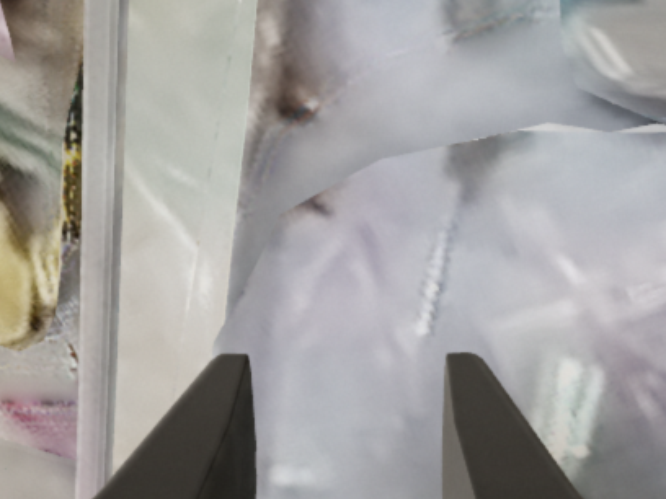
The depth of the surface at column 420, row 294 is 8.5 in.
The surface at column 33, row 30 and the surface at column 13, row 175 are 1.1 in apart.
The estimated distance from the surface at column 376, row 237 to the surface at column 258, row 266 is 0.8 in.
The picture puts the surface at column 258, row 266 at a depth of 8.9 in.
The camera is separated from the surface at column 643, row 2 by 6.8 in.
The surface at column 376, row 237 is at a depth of 8.5 in.
